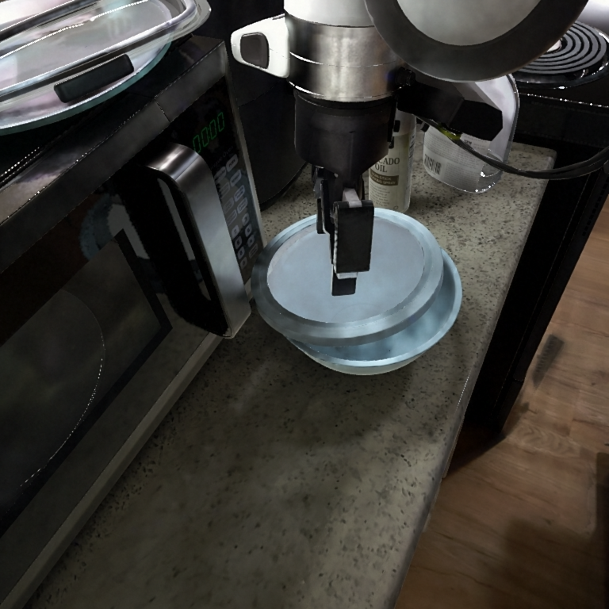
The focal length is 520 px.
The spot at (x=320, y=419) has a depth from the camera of 19.8 inches.
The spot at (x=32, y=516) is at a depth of 15.0 inches.
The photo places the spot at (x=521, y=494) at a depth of 50.1 inches.
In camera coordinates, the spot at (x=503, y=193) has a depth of 26.7 inches.
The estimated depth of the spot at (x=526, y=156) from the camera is 28.5 inches.
